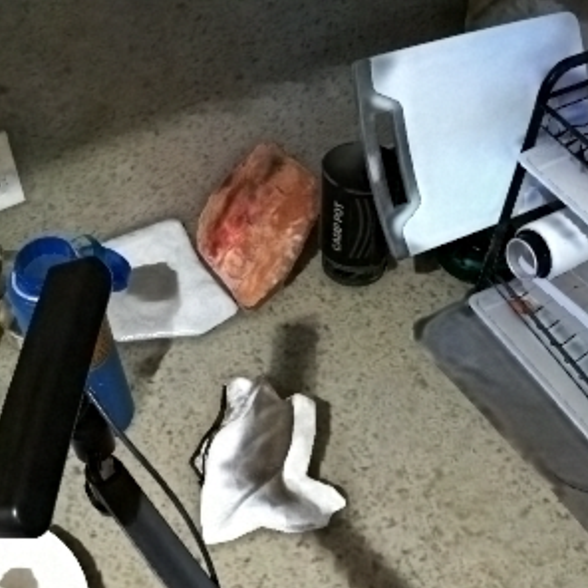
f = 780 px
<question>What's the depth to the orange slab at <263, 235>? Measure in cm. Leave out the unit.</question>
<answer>105.4</answer>
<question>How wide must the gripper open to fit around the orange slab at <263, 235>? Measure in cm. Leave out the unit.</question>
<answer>19.2</answer>
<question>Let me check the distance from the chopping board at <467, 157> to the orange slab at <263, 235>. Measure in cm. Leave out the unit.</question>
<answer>30.1</answer>
